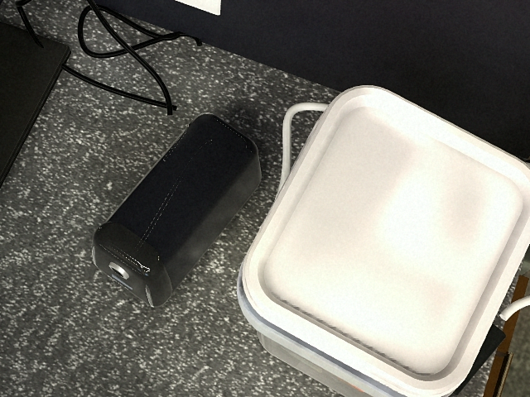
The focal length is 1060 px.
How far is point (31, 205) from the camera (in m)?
1.032
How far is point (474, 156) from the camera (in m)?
0.810
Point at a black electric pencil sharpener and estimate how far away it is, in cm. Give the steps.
Location: (213, 196)
Edge pixels: (117, 282), (238, 131)
Span in pixels = √((238 - 117)² + (282 - 131)²) = 193 px
Physical span ≈ 17.6 cm
Distance = focal length · physical span / span in pixels = 1060 · 17.6 / 193 = 96.7 cm
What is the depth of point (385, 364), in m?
0.754
